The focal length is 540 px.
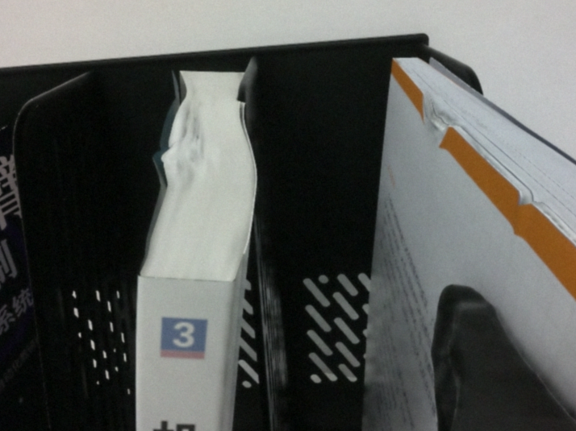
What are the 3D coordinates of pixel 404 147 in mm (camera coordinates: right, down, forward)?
(43, -25, 200)

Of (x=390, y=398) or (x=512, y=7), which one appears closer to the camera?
(x=390, y=398)

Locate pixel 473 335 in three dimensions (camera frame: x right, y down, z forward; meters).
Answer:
(0.032, 0.020, 0.092)

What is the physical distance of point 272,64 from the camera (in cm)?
26.5

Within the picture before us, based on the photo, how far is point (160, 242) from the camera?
90mm

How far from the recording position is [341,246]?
306mm

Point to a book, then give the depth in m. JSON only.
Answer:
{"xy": [201, 201], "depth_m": 0.107}

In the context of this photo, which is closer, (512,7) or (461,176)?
(461,176)

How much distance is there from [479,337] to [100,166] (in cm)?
21.8

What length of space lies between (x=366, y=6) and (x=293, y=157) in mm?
104

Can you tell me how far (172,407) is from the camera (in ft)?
0.295

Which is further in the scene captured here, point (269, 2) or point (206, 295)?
point (269, 2)

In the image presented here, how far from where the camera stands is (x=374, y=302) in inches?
10.39

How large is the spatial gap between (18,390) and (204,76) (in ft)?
0.561

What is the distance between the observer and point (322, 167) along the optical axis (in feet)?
0.940

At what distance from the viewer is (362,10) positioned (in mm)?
315

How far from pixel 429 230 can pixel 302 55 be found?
0.137 meters

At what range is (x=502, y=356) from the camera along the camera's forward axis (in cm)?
8.5
